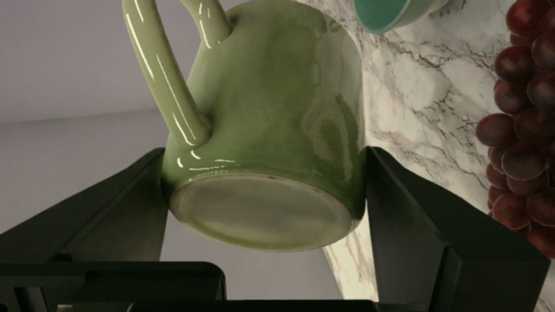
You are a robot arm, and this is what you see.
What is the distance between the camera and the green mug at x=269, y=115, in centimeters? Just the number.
12.1
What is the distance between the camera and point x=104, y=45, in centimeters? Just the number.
69.0
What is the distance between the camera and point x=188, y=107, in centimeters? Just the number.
12.0
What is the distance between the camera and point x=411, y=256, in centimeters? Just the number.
10.8
